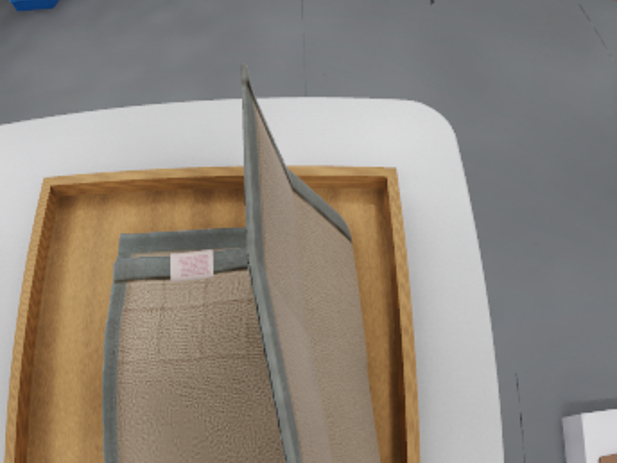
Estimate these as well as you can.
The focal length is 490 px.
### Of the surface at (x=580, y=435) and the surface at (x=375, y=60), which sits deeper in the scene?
surface at (x=375, y=60)

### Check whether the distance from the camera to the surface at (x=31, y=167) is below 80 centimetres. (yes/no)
Yes

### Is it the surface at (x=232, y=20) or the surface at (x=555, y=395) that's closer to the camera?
surface at (x=555, y=395)

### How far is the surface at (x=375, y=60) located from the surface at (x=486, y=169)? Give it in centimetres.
50

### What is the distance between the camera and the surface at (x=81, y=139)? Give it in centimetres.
37

